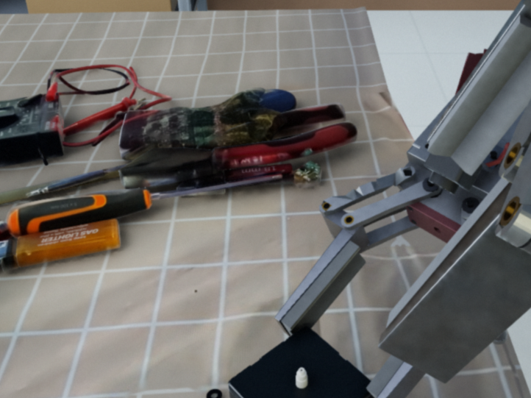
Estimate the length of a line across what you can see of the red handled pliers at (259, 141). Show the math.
True size ≈ 20.2 cm
Edges: (119, 170), (352, 122)
Apparent size = √((352 - 119)² + (170 - 122)²) = 238 px
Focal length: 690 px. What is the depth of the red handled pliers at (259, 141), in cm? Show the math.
Depth = focal length · true size / apparent size = 690 · 20.2 / 238 = 58.6 cm
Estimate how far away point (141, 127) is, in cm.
61.7
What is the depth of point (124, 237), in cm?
52.2
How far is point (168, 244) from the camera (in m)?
0.516
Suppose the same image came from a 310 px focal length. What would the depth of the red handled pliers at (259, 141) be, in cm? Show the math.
Depth = focal length · true size / apparent size = 310 · 20.2 / 238 = 26.3 cm
